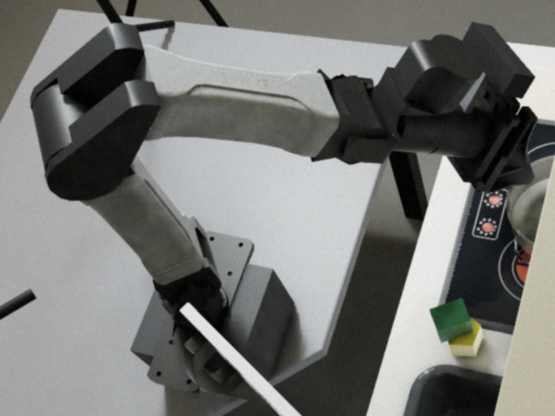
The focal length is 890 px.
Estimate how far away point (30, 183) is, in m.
1.36
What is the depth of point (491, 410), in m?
0.99
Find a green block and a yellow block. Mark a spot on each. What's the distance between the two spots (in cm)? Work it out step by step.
Green block: at (457, 324), depth ~ 90.7 cm
Yellow block: at (471, 340), depth ~ 93.6 cm
Gap in the image plane ~ 2.7 cm
Depth gap = 93.6 - 90.7 = 2.9 cm
Straight-line distance = sqrt(gap in the image plane**2 + depth gap**2) = sqrt(2.7**2 + 2.9**2) = 4.0 cm
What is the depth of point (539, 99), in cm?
109.4
